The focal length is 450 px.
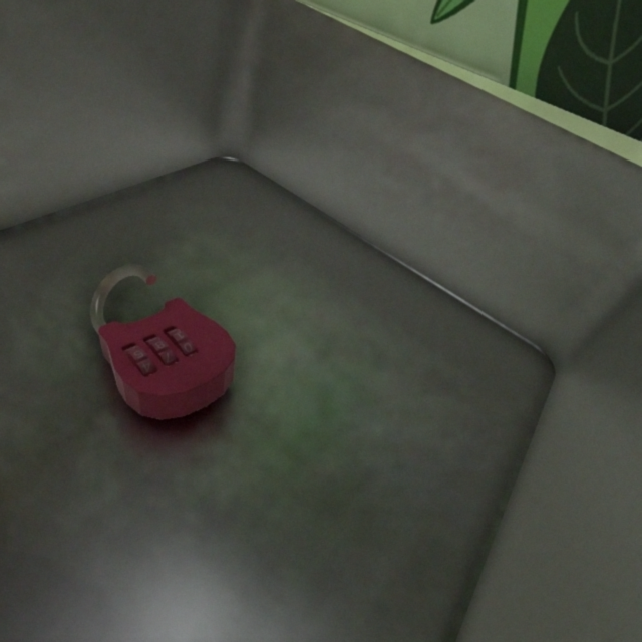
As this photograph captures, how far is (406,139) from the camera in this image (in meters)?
0.164

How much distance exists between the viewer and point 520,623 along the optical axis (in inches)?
3.10

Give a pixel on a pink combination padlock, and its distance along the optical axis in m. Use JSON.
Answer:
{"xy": [155, 377], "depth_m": 0.110}

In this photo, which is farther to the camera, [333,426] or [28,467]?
[333,426]

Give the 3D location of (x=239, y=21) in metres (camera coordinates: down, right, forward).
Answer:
(-0.117, -0.032, 0.174)

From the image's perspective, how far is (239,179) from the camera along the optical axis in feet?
0.678

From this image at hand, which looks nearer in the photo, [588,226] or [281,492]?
[281,492]

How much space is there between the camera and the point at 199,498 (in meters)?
0.106

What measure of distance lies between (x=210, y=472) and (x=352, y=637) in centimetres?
4.8

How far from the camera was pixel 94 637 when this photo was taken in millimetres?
85

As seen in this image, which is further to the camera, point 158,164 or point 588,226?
point 158,164

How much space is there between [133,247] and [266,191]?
0.071m

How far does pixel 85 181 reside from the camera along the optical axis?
0.531 feet

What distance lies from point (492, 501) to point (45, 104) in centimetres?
17.6

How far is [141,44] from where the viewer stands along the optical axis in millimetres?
149

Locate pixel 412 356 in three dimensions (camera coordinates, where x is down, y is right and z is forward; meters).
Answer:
(0.012, 0.032, 0.156)

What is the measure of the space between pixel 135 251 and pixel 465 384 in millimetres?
124

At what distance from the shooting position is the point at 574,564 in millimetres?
75
